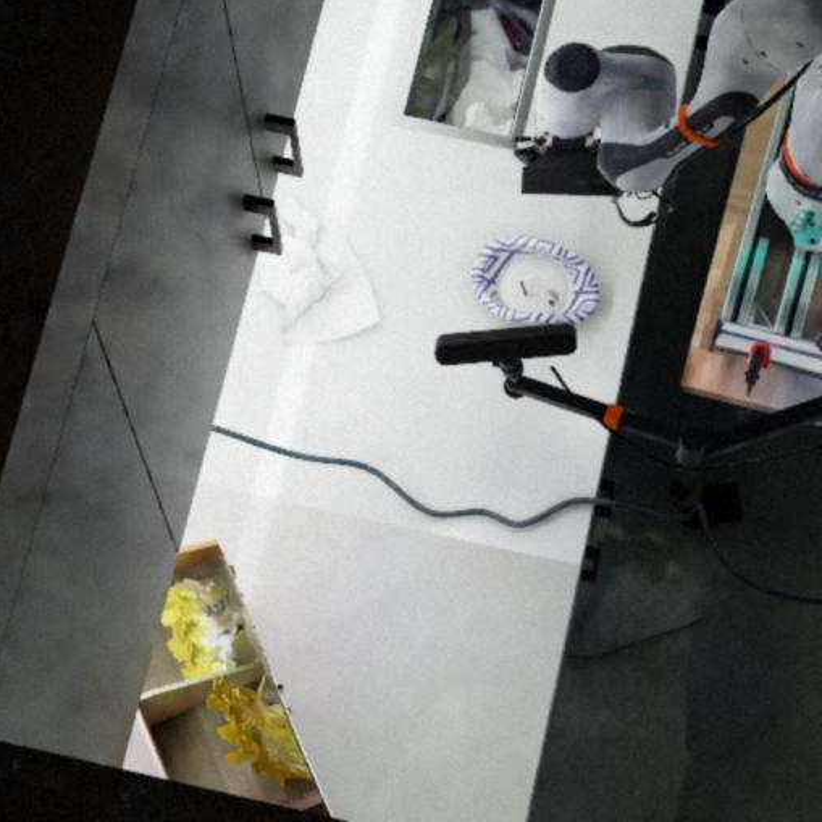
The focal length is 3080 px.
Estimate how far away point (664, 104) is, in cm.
390.3
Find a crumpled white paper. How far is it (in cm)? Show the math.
Location: (323, 293)
Endpoints: (284, 202), (337, 339)
Span in the image = sqrt((337 - 284)**2 + (339 - 202)**2) = 147 px
Physical span ~ 21.0 cm
Depth = focal length * physical span / span in the image = 3080 * 21.0 / 147 = 440.0 cm
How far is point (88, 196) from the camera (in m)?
2.636
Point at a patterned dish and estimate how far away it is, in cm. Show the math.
Location: (498, 264)
Endpoints: (471, 277), (597, 282)
Span in the image = sqrt((597 - 471)**2 + (282 - 277)**2) = 126 px
Physical span ~ 17.1 cm
Depth = focal length * physical span / span in the image = 3080 * 17.1 / 126 = 418.0 cm
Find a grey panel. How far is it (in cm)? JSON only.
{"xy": [184, 323], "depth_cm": 323.6}
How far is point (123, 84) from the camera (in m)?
2.686
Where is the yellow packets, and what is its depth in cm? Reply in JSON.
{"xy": [255, 717], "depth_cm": 369.5}
